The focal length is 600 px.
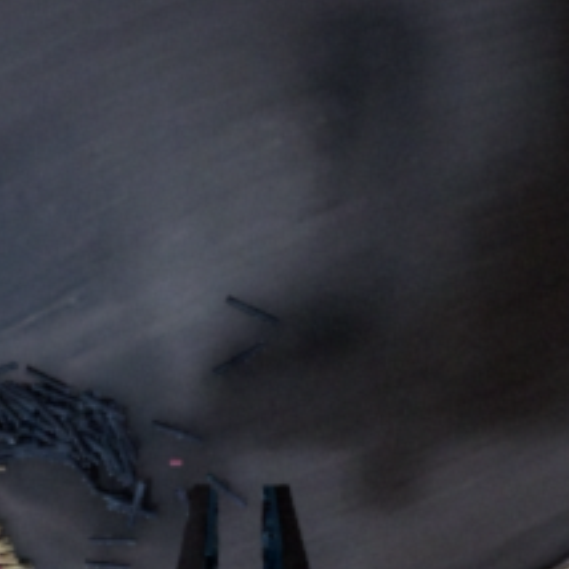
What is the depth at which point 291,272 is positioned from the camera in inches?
9.68

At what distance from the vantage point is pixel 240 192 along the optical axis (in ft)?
0.785

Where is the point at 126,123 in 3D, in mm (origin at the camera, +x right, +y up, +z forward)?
(-63, 66, 231)

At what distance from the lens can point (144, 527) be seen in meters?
0.258

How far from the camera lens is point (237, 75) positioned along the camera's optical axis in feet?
0.762

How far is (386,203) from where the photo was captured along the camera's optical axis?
24.5 cm

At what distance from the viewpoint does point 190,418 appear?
0.825ft

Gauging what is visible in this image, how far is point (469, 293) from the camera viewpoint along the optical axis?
25.4cm

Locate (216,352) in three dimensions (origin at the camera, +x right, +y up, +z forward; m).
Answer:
(-0.028, -0.028, 0.248)

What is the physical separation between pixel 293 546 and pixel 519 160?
0.611 feet

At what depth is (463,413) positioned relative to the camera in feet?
0.862

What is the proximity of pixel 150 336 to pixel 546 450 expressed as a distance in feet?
0.648

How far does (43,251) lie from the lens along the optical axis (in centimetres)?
23.5

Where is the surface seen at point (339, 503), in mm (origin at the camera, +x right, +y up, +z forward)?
(26, -101, 264)
